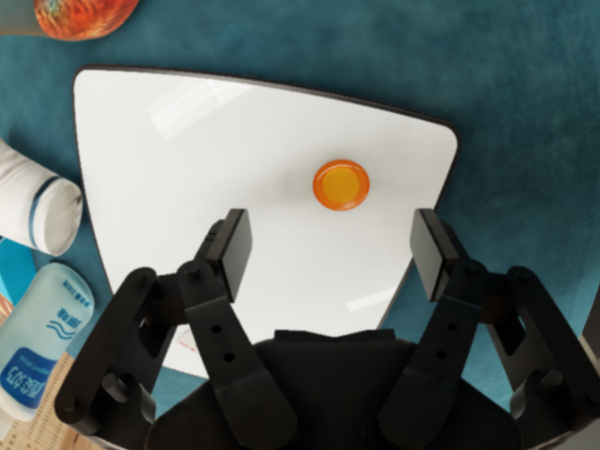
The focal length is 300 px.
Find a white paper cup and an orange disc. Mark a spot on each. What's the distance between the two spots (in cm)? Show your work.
White paper cup: at (47, 210), depth ≈ 12.4 cm
Orange disc: at (348, 184), depth ≈ 14.8 cm
Offset in the image plane ≈ 17.7 cm
Depth offset = 14.8 - 12.4 = 2.4 cm
Distance = √(offset in the image plane² + depth offset²) = √(17.7² + 2.4²) = 17.9 cm
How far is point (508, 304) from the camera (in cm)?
8.2
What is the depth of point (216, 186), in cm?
15.9
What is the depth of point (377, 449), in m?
0.04
